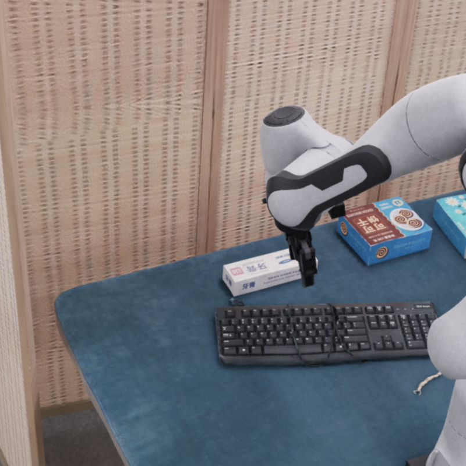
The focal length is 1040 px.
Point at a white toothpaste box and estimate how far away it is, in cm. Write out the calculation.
Pixel: (271, 265)
Opposite edges: (256, 256), (264, 288)
Size in the image = √((264 - 256)² + (288 - 256)²) = 33 px
True size ≈ 6.9 cm
Depth = focal length × true size / size in the image = 1040 × 6.9 / 33 = 217.5 cm
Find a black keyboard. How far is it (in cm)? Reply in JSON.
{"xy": [246, 324], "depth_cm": 202.1}
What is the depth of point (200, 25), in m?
2.194
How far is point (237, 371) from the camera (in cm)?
194.8
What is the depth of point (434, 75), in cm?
263.4
